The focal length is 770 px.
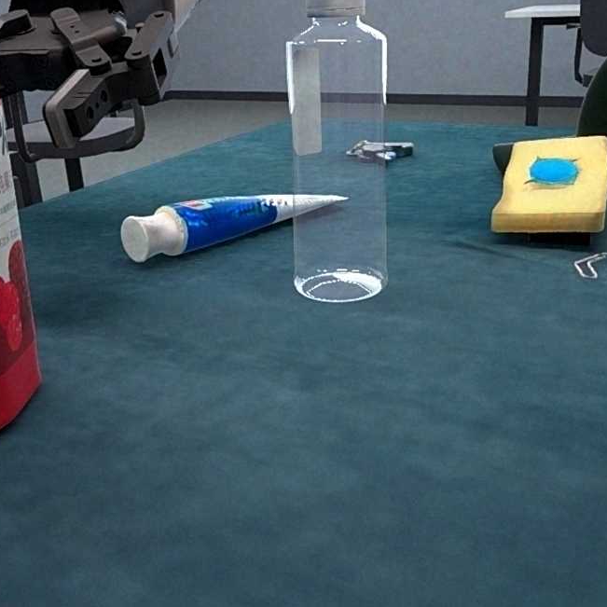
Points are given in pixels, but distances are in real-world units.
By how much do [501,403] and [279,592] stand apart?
14.4cm

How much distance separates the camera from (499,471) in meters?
0.292

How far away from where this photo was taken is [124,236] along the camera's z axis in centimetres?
53.1

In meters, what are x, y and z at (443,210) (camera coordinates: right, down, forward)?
(0.114, -0.076, 0.624)

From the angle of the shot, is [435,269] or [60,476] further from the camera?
[435,269]

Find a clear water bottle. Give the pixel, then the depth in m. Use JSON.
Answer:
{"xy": [342, 88], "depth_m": 0.405}

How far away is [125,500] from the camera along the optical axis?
0.287 meters

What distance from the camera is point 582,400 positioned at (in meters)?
0.337

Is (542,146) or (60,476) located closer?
(60,476)

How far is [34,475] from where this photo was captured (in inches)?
12.00

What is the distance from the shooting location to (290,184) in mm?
732

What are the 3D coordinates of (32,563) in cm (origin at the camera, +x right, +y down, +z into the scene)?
(-9.0, 8.6, 25.8)

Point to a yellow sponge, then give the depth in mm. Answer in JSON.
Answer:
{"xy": [542, 185], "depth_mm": 550}

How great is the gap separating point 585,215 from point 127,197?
409 mm

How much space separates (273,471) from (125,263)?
0.281 m

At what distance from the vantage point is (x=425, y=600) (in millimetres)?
233

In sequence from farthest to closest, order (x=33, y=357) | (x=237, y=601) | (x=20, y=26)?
(x=20, y=26) → (x=33, y=357) → (x=237, y=601)

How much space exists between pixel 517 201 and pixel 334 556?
1.160 ft

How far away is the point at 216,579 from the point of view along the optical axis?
24.6 centimetres
